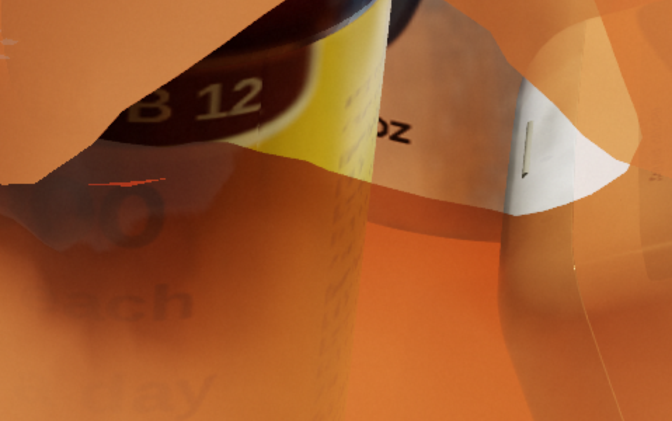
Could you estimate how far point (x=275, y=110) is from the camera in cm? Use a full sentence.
The range from the camera to point (x=275, y=110) is 30.1 cm.
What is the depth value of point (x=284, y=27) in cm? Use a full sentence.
The distance from the camera to point (x=284, y=27) is 29.6 cm.
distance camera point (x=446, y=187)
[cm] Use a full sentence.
From the look of it, point (x=446, y=187) is 40.5 cm from the camera.
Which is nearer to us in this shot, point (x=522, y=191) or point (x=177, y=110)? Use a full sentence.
Between point (x=522, y=191) and point (x=177, y=110), the one closer to the camera is point (x=177, y=110).
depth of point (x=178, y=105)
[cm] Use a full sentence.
Relative to the camera, point (x=178, y=105) sits at a depth of 29.6 cm.
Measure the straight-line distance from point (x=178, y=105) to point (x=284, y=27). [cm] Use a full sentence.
The straight-line distance between point (x=178, y=105) and point (x=284, y=27) is 1.1 cm.
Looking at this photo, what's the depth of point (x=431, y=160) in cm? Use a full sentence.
Seen from the camera, point (x=431, y=160) lies at a depth of 40.3 cm.
